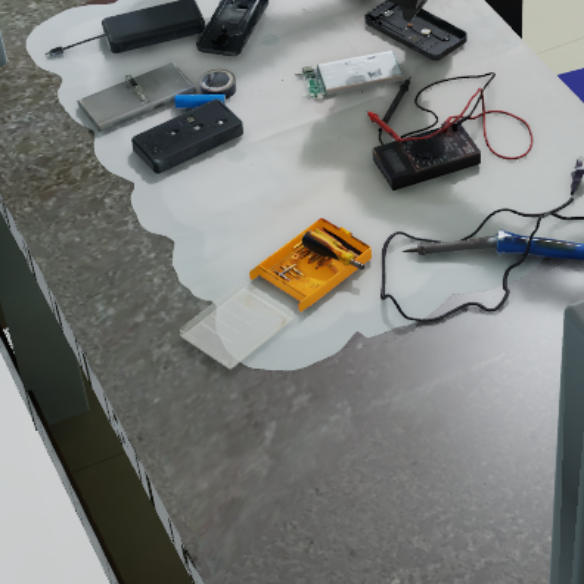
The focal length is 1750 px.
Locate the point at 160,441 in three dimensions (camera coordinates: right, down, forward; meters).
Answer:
(-0.150, 0.170, 1.974)

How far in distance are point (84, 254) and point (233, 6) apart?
54.0cm

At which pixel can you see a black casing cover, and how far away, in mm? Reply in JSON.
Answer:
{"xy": [239, 8], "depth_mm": 2555}

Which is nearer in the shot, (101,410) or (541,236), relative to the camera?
(541,236)

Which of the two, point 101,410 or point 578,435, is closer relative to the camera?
point 578,435

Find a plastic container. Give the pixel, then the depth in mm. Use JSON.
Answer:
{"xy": [249, 311], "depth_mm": 2108}

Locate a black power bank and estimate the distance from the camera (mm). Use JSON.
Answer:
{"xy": [161, 21], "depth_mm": 2514}

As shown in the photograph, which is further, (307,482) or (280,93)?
(280,93)

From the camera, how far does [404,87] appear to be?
7.812 feet

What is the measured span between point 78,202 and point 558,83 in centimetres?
66.6

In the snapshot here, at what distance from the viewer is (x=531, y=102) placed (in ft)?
7.725

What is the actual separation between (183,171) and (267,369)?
1.252ft

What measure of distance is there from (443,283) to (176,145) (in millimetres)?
428

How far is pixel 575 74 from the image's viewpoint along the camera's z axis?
286.8 cm

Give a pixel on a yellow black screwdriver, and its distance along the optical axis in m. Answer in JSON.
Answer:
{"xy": [313, 242], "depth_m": 2.145}

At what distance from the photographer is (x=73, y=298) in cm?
215.2

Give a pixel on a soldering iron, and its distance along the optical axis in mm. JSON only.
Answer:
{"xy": [518, 245], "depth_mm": 2131}

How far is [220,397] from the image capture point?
2.016 metres

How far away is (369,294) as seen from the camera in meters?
2.118

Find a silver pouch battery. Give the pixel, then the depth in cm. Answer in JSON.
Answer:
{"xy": [326, 80], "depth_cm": 240.4}

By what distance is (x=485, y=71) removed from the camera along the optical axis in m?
2.410

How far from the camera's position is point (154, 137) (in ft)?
7.630

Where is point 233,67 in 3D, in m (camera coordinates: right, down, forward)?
(-0.082, -0.315, 2.460)
